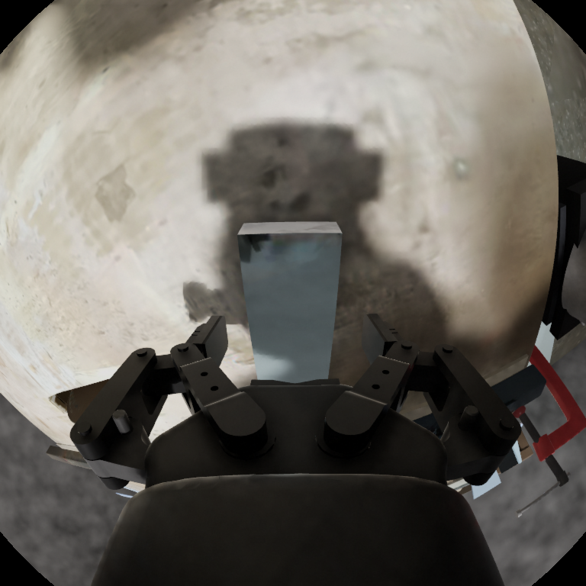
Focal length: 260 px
**Question:** Up-down offset from the TCP line to the spot at pixel x=509, y=387, per the wrist camera, in centimetres?
**Answer:** Down 10.6 cm.

**Question:** Tell me how far the end effector's fingertips are from the spot at pixel x=556, y=328. Give it in centimetres.
**Answer:** About 29.0 cm.

**Question:** The spot at pixel x=550, y=309 closer than 15 cm to the fingertips?
**Answer:** No.

**Question:** Where's the spot at pixel x=509, y=387 relative to the claw, left or right?
**Answer:** Right.

**Question:** Along the approach vector, what's the offset from the TCP to the spot at pixel x=509, y=387, in centimetres?
**Answer:** About 3.3 cm.

